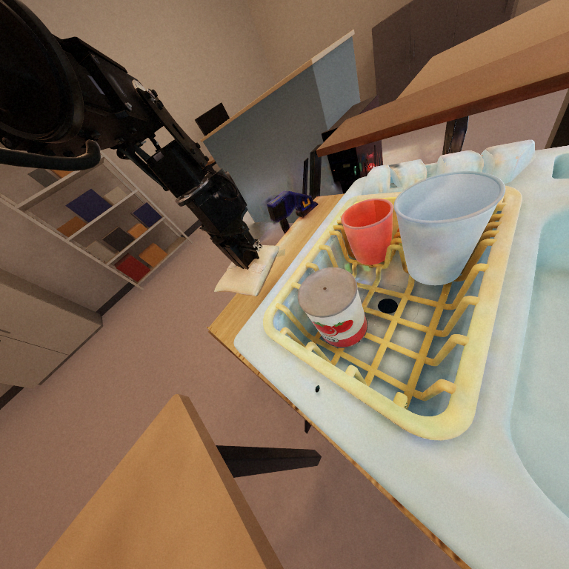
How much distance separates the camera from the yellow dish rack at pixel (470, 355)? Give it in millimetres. 87 mm
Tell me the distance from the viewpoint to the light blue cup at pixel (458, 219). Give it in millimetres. 98 mm
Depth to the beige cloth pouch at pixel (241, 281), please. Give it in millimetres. 233 mm
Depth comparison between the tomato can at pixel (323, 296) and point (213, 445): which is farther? point (213, 445)
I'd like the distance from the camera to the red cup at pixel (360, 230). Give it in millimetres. 158 mm
